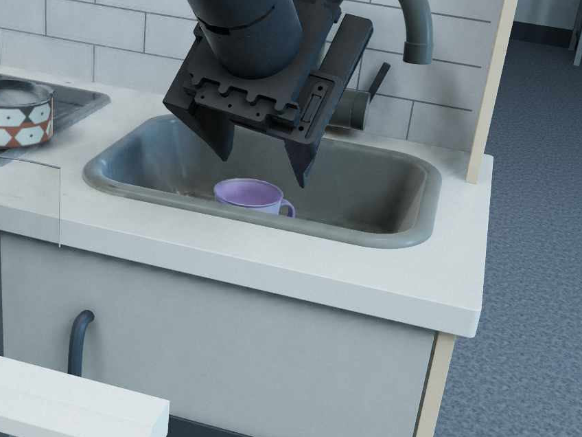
- Tell me how much more distant point [13, 62] is than the tap lever at [361, 102]. [centimetres] Round it.
= 11
- How much is the distance from point [13, 62] to the tap lever at [361, 102]? [centimetres] Round it.
= 34
- depth of the patterned bowl at [4, 126]
[centimetres] Round it.
= 57
- Tell me how far into the scene point [456, 378] sits, measured from the camera. [centimetres] Round it.
= 153
- What is the distance between the camera and point [450, 20]? [centimetres] Round it.
= 67
- Out of point [380, 322] and point [572, 290], which is closer in?
= point [380, 322]
- between point [511, 251] and point [215, 22] which is further from camera
= point [511, 251]
